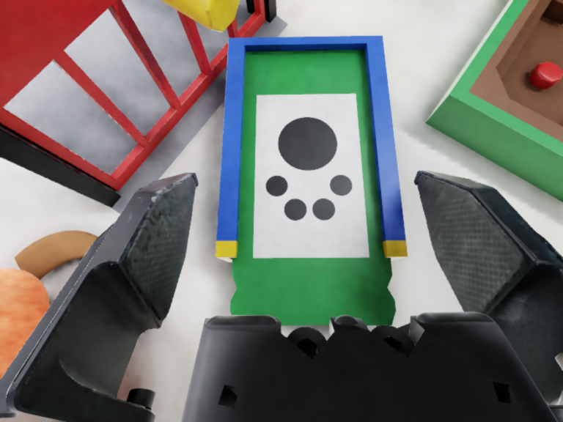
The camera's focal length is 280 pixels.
<question>How much distance separates the camera from the red cylinder at (553, 72) (cm)?</question>
<answer>The camera is 13.8 cm from the red cylinder at (553, 72).</answer>
<question>depth of point (147, 42)
(Unit: cm)</question>
<answer>It's 15.5 cm away.</answer>
<question>please estimate depth for point (41, 46)
(Unit: cm)</question>
<answer>The depth is 7.6 cm.</answer>
<question>Now find how far the red cylinder at (553, 72) is from point (436, 204). (Unit: cm)</question>
<answer>Roughly 11.5 cm in a straight line.</answer>
<question>Which is at less depth: point (108, 66) or point (181, 3)?</question>
<answer>Point (181, 3), I think.</answer>
<question>what depth is point (436, 204) at
(Unit: cm)</question>
<answer>Roughly 9.2 cm from the viewpoint.</answer>
<question>distance camera point (145, 25)
(Unit: cm)</question>
<answer>Point (145, 25) sits about 15.9 cm away.</answer>
